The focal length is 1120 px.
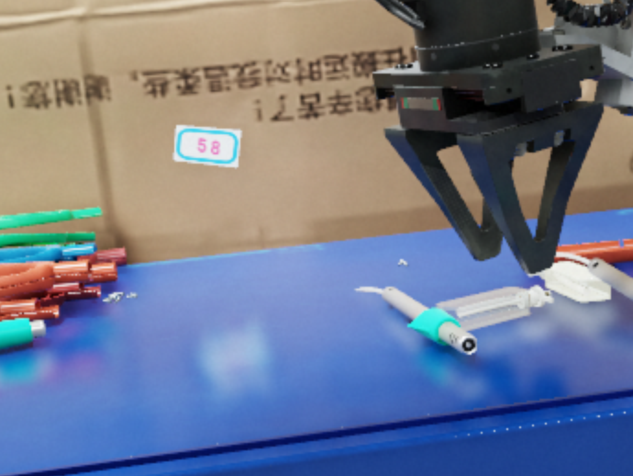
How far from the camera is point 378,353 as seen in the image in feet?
1.635

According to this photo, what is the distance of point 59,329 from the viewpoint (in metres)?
0.611

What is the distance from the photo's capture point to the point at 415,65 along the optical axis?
54.1 centimetres

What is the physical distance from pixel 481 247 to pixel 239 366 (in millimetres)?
135

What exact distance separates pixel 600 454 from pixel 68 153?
476 mm

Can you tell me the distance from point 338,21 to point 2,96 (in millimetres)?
227

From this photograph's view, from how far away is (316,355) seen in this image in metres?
0.507

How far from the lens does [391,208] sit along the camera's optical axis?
0.793 meters

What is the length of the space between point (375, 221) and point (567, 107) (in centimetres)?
30.8

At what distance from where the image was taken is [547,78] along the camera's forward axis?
46.8 cm

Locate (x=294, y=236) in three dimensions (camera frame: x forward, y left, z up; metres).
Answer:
(0.792, 0.015, 0.001)

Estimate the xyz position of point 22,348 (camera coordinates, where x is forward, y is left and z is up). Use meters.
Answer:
(0.580, 0.147, -0.056)

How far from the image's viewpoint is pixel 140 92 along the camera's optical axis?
766 millimetres

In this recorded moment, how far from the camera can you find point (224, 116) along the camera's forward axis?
77.3 centimetres

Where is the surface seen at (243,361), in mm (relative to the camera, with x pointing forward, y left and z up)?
(511, 33, -56)

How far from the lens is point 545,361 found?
0.460 meters

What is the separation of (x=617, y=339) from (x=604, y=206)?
13.52 inches
